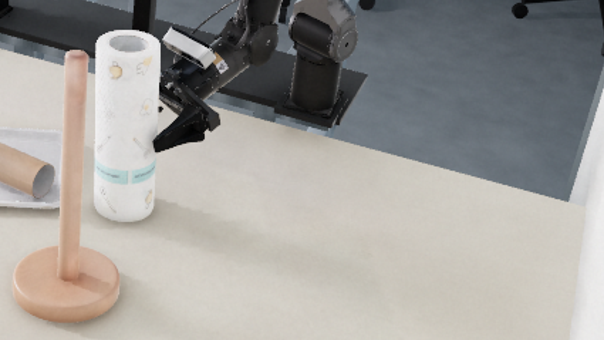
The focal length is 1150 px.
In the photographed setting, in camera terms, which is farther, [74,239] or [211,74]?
[211,74]

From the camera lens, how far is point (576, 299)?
1.510 meters

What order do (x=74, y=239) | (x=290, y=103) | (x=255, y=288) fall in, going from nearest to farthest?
(x=74, y=239) → (x=255, y=288) → (x=290, y=103)

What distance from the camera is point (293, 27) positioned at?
1760mm

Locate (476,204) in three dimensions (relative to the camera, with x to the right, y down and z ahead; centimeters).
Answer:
(25.8, 5.0, 170.3)

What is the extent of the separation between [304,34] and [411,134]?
1.677 m

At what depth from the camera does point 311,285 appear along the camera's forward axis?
148.3cm

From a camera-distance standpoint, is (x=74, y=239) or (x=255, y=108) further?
(x=255, y=108)

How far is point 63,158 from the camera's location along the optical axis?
1301mm

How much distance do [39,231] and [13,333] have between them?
203mm

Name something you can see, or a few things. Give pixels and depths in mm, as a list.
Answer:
- white paper towel roll (115, 71): 1423 mm
- wooden paper towel holder (87, 272): 1405 mm

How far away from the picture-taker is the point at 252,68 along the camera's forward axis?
1.907 metres

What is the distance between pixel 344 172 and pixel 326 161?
0.125 feet

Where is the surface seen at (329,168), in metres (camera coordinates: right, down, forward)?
(0.040, -0.002, 1.730)

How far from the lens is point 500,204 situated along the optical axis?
1.712 metres

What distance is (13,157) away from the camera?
1.543m

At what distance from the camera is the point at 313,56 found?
1.756 metres

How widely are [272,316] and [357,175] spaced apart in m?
0.370
